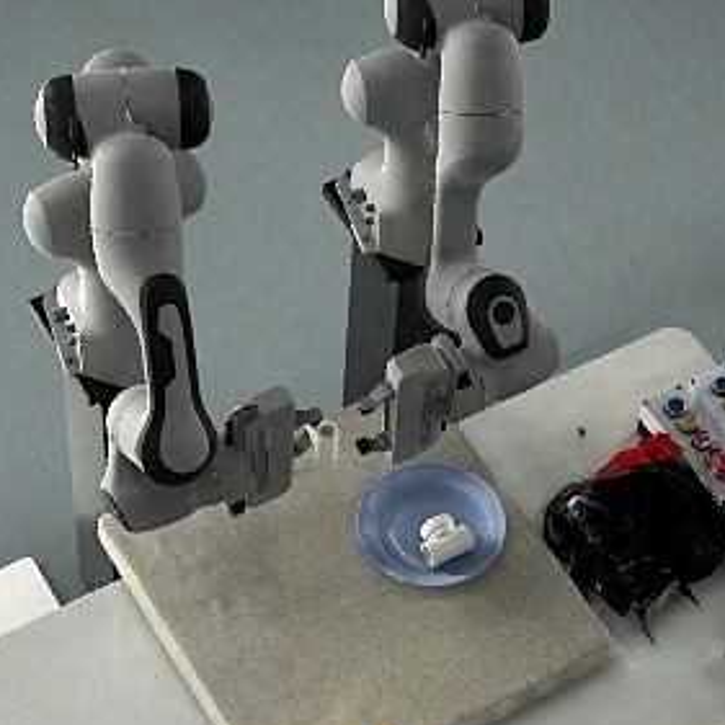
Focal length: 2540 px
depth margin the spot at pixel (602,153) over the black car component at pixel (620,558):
1.5 m
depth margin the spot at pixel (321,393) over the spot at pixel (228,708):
1.3 m
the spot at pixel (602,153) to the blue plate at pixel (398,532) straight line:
1.7 m
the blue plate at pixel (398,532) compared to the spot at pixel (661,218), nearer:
the blue plate at pixel (398,532)
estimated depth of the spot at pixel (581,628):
3.4 m
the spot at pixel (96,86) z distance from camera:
3.1 m
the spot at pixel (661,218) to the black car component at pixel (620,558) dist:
1.5 m
